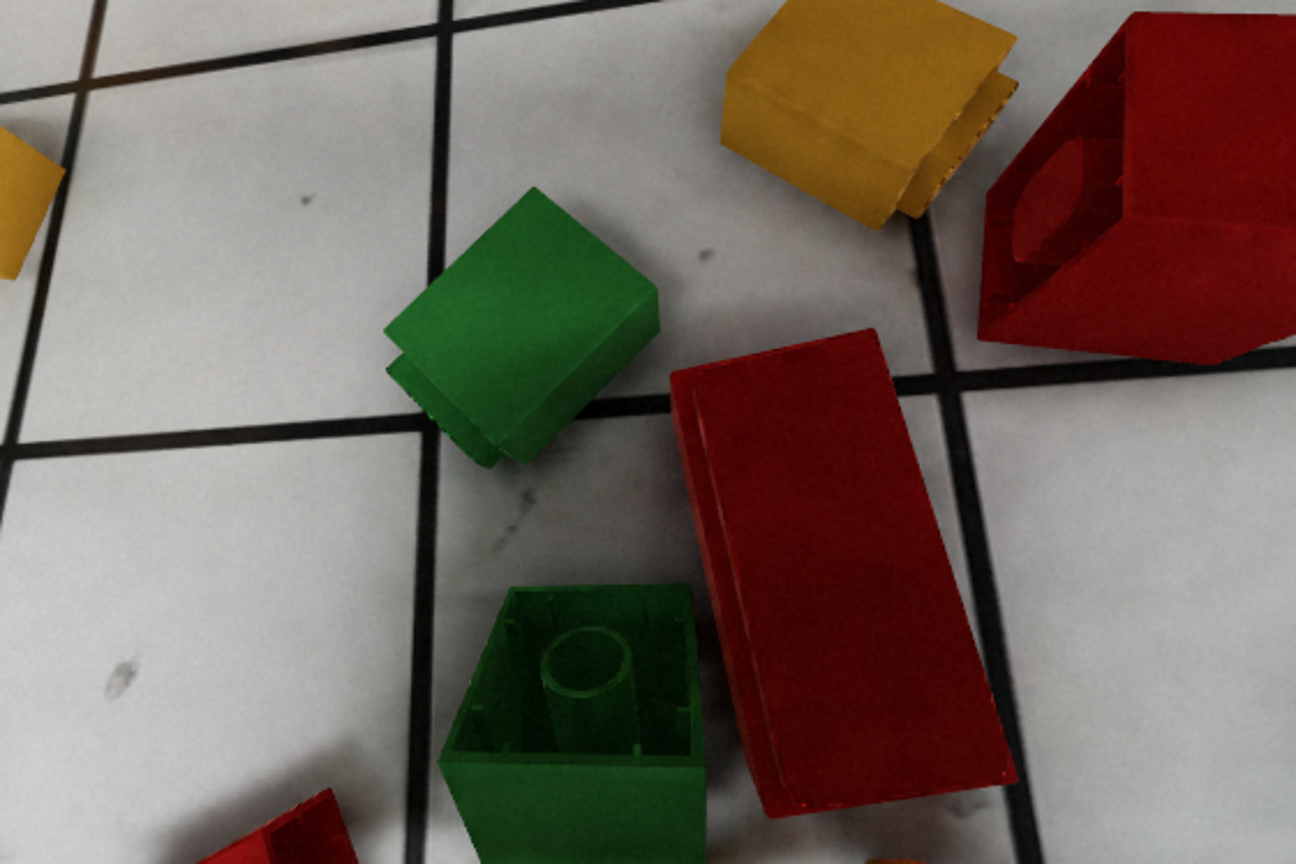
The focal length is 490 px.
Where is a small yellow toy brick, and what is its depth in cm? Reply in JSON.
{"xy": [818, 114], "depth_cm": 8.5}
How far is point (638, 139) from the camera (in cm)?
10.7
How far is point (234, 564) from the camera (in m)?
0.099
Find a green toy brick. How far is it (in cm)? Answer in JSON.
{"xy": [502, 324], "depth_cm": 8.5}
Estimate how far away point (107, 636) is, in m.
0.099
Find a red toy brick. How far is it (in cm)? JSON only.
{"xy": [1193, 259], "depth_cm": 6.4}
